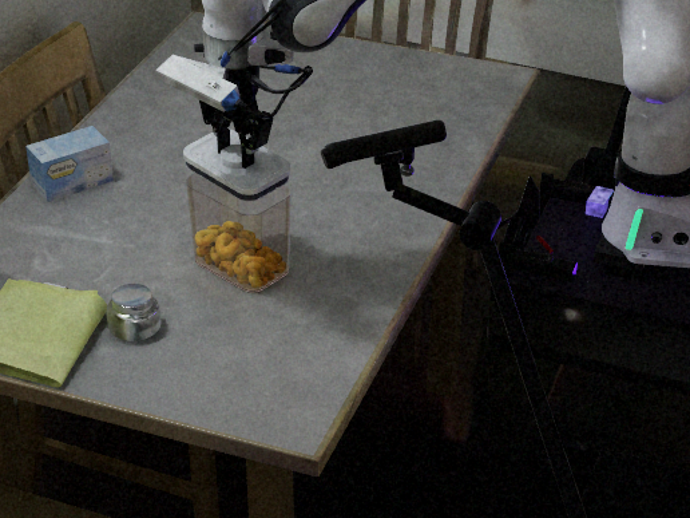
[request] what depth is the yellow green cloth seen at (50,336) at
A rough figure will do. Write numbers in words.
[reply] two hundred twenty centimetres
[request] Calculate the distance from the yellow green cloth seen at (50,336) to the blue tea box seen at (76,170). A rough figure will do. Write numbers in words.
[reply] forty-four centimetres
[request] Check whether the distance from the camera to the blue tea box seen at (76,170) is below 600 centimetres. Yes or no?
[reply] yes
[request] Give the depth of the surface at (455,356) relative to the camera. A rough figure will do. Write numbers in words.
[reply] three hundred twenty-five centimetres
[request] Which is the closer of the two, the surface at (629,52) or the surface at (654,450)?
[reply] the surface at (629,52)
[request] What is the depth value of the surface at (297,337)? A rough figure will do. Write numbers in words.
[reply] two hundred twenty-four centimetres
